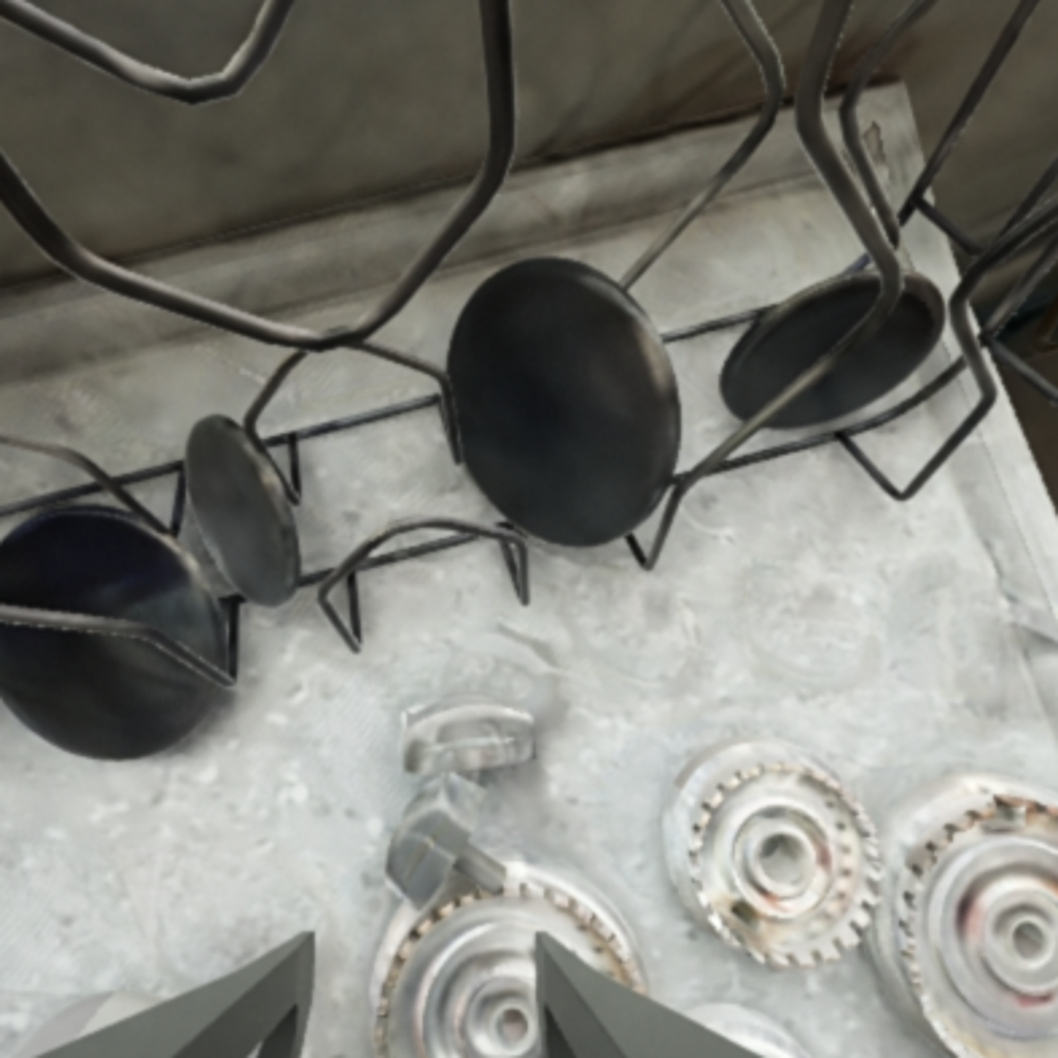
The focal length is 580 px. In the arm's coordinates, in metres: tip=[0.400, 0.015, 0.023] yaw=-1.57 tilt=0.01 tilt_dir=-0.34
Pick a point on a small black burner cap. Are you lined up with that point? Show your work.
Small black burner cap: at (249, 518)
Going straight down, the gripper lands at: (431, 854)
Error right in the image ≈ -0.060 m
Error up in the image ≈ 0.105 m
Image right, in the arm's axes = (cos(yaw), sin(yaw)) = (cos(-1.57), sin(-1.57)) = (0.001, -1.000)
Image up, in the arm's axes = (-sin(yaw), cos(yaw)) = (1.000, 0.001)
Move = error right * image right + error up * image up = -0.060 * (0.001, -1.000) + 0.105 * (1.000, 0.001) = (0.105, 0.060) m
Target = tip + move = (0.400, 0.015) + (0.105, 0.060) = (0.505, 0.075) m
Distance to move = sqrt(0.105^2 + 0.060^2) = 0.121 m
Lined up (within 0.02 m)? 0.121 >= 0.02, so no
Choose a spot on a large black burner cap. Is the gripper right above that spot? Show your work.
Large black burner cap: at (545, 413)
Going straight down, the gripper lands at: (431, 854)
Error right in the image ≈ 0.036 m
Error up in the image ≈ 0.139 m
Image right, in the arm's axes = (cos(yaw), sin(yaw)) = (cos(-1.57), sin(-1.57)) = (0.001, -1.000)
Image up, in the arm's axes = (-sin(yaw), cos(yaw)) = (1.000, 0.001)
Move = error right * image right + error up * image up = 0.036 * (0.001, -1.000) + 0.139 * (1.000, 0.001) = (0.139, -0.036) m
Target = tip + move = (0.400, 0.015) + (0.139, -0.036) = (0.539, -0.021) m
Distance to move = sqrt(0.139^2 + (-0.036)^2) = 0.144 m
Lined up (within 0.02 m)? 0.144 >= 0.02, so no
